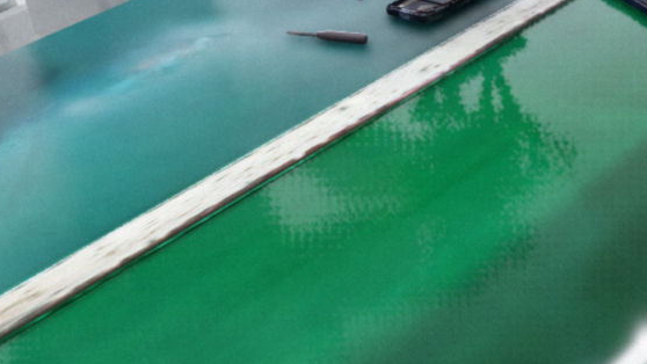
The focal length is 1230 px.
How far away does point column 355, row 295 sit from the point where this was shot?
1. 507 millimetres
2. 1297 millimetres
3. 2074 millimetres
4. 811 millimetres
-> 4
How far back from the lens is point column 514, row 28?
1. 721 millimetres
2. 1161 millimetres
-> 2
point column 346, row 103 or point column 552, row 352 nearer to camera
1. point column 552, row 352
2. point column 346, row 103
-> 1
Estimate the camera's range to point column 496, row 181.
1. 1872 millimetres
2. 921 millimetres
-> 2
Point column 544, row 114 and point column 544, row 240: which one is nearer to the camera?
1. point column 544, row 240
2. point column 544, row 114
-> 1
